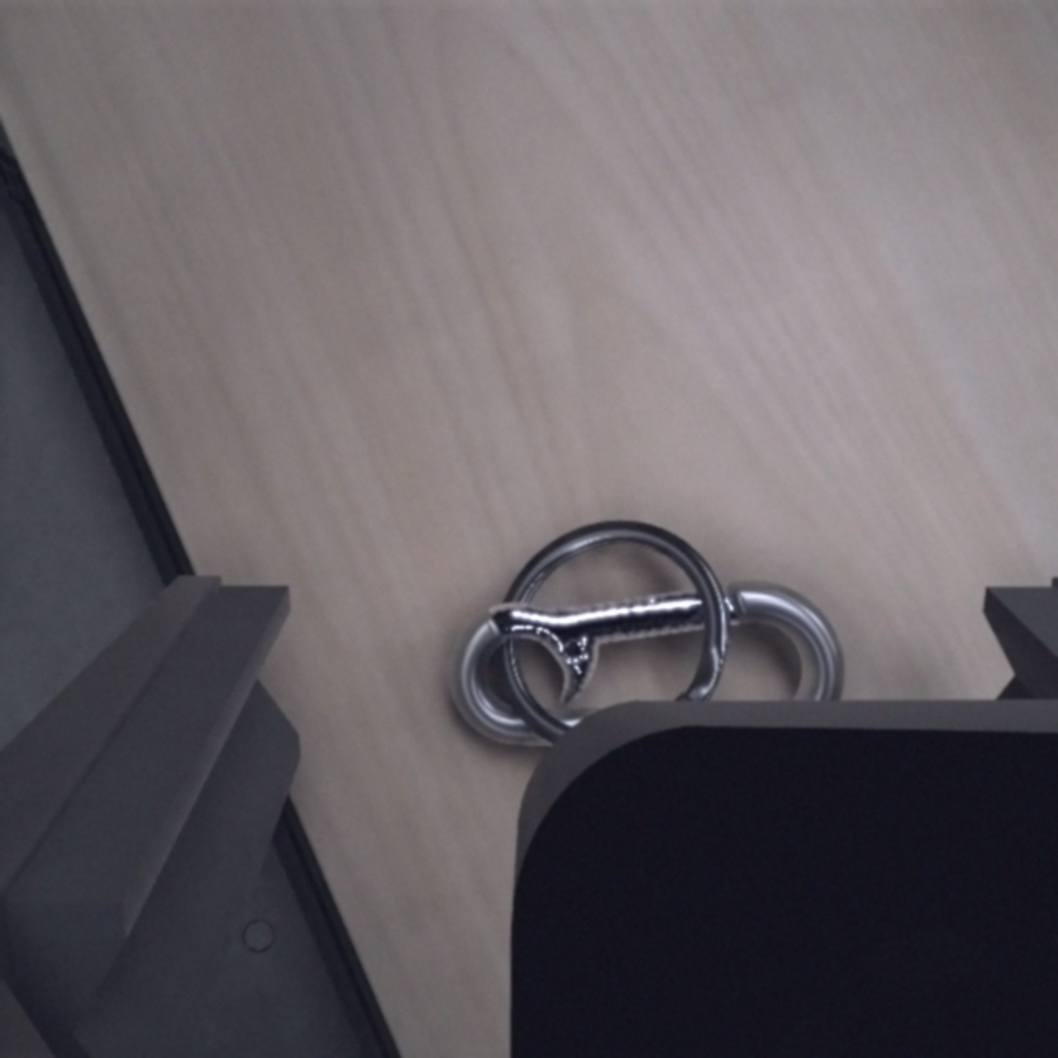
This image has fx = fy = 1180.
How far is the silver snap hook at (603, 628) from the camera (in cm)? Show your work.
True size ≈ 4.4 cm
Opposite edges: (453, 652), (806, 597)
Size in the image = sqrt((806 - 453)^2 + (652 - 597)^2) = 357 px
Distance from the camera = focal length * true size / size in the image = 1180 * 4.4 / 357 = 14.5 cm
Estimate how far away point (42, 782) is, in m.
0.087
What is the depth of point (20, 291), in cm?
38.1
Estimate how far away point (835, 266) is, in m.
0.158
